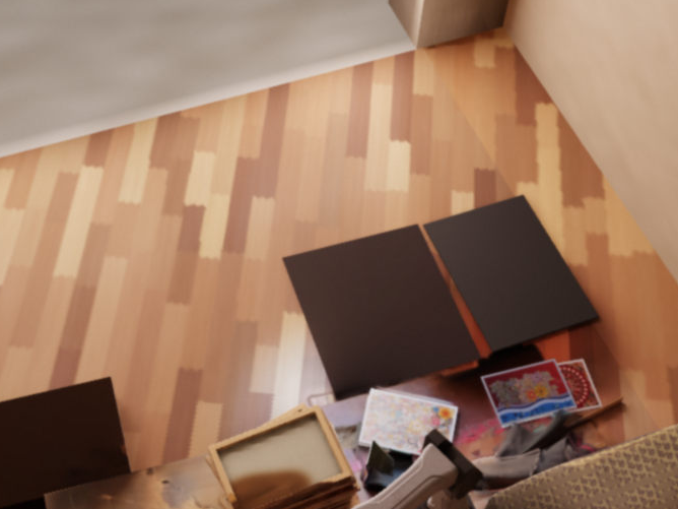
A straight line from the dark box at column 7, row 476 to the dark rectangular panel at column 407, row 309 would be 3.2 feet long.
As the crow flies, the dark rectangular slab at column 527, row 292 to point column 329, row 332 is 1.6 feet.
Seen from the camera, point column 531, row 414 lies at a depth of 8.1 feet.
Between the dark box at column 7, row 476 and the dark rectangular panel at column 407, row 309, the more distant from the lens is the dark rectangular panel.
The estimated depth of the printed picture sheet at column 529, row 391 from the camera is 8.2 feet.
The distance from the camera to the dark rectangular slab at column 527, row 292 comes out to 8.7 feet.
